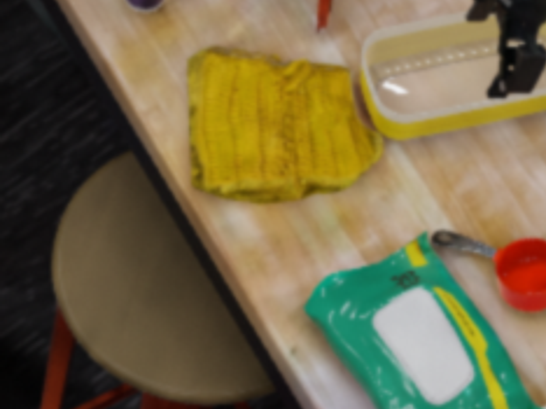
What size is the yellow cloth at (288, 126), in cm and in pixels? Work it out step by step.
True size ≈ 18.8 cm
Edges: (189, 126), (363, 126)
Size in the image = 363 - 189 = 174 px
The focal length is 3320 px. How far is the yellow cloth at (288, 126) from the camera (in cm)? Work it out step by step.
Distance from the camera = focal length · true size / size in the image = 3320 · 18.8 / 174 = 358.7 cm
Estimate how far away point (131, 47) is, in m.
3.603
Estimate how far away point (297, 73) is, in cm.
361.5
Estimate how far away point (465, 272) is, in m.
3.540
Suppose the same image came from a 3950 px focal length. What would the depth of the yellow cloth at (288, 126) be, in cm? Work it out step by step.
Distance from the camera = focal length · true size / size in the image = 3950 · 18.8 / 174 = 426.8 cm
